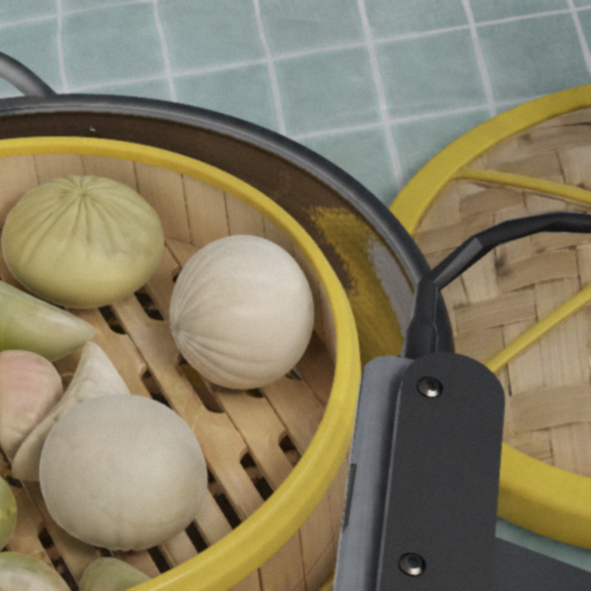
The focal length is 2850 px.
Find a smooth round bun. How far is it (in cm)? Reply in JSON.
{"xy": [103, 476], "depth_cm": 84.6}
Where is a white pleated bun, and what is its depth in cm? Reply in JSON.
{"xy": [221, 308], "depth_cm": 89.1}
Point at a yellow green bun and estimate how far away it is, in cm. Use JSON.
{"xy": [110, 242], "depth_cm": 93.2}
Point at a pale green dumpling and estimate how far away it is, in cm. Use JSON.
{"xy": [49, 331], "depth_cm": 92.3}
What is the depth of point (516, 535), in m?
0.922
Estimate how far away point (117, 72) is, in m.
1.112
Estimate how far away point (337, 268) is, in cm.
96.0
